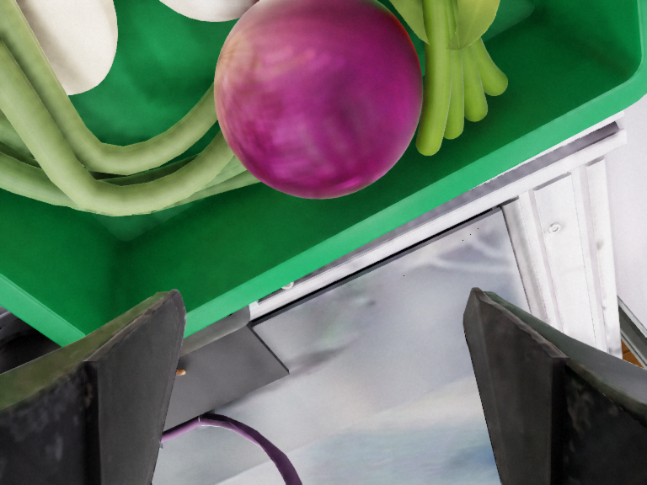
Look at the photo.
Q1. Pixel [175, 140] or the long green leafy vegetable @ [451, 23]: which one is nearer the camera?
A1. The long green leafy vegetable @ [451, 23]

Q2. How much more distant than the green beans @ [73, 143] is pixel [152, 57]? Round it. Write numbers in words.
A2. Three centimetres

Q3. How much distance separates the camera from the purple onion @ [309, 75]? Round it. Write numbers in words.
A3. Fifteen centimetres

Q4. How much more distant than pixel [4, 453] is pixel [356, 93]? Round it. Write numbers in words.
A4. Eight centimetres

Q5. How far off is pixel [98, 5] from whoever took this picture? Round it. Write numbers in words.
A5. Fifteen centimetres

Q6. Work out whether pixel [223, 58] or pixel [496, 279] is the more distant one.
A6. Pixel [496, 279]

